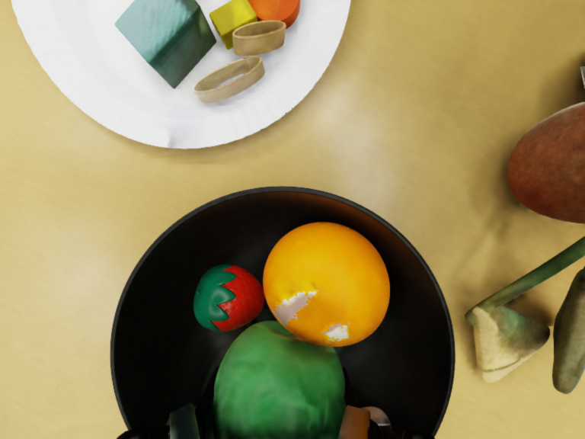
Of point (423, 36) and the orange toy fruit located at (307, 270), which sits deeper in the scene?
point (423, 36)
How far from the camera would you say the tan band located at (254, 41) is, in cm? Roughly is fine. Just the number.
15
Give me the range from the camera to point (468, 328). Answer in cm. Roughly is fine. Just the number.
18
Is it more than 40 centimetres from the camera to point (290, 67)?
no
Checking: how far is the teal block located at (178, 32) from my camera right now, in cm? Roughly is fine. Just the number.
14
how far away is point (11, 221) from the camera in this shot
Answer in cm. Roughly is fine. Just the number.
18
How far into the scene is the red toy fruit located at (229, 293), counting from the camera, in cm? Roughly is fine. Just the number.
13
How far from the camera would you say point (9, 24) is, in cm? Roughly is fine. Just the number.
17
